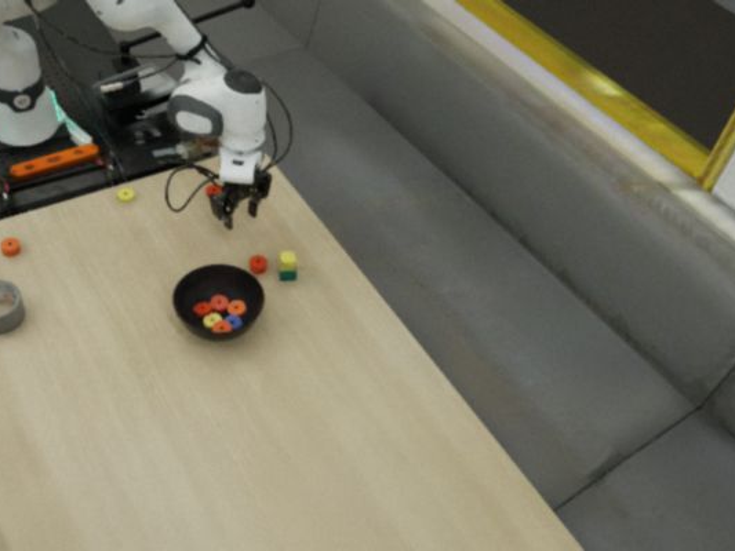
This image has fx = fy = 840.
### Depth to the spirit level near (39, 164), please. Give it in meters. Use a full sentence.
The spirit level near (39, 164) appears at a camera distance of 1.82 meters.

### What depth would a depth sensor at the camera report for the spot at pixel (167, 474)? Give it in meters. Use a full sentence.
The scene depth at the spot at pixel (167, 474) is 1.38 meters.

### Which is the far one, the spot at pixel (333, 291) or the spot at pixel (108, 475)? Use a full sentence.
Between the spot at pixel (333, 291) and the spot at pixel (108, 475), the more distant from the lens is the spot at pixel (333, 291).

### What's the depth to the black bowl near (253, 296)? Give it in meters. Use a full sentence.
The scene depth at the black bowl near (253, 296) is 1.62 meters.

